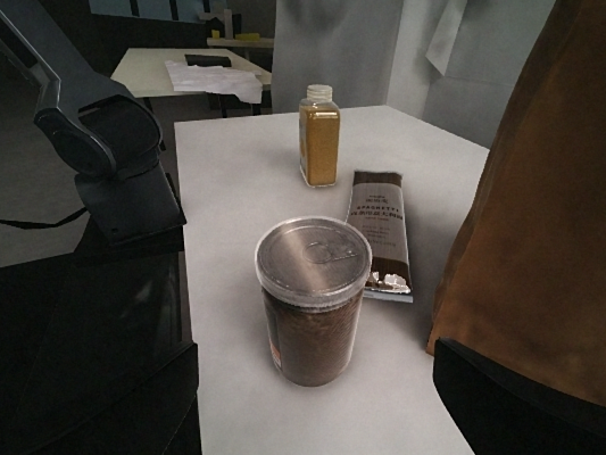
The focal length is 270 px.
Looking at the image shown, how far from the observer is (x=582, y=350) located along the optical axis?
0.457ft

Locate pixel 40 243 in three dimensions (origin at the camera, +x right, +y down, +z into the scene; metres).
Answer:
(-1.360, 0.085, 1.537)

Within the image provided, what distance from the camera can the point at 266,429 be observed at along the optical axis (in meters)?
0.202

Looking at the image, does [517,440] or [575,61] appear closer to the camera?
[517,440]

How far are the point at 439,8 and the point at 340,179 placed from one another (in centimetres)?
84.2

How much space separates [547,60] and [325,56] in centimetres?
86.5

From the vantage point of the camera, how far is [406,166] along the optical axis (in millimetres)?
555

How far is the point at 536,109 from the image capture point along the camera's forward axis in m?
0.113

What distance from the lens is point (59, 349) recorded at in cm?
29.0

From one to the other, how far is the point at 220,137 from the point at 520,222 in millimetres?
674

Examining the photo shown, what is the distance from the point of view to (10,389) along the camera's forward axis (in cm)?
29.3

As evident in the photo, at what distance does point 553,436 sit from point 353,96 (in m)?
1.050

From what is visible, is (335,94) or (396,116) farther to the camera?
(335,94)

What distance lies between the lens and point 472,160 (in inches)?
22.79

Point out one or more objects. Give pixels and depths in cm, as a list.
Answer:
- cylindrical container [316, 251]: 17.2 cm

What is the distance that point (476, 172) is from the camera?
0.534 m

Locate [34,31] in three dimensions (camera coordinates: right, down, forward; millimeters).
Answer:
(-245, -181, 271)

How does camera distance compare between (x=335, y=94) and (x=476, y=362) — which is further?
(x=335, y=94)
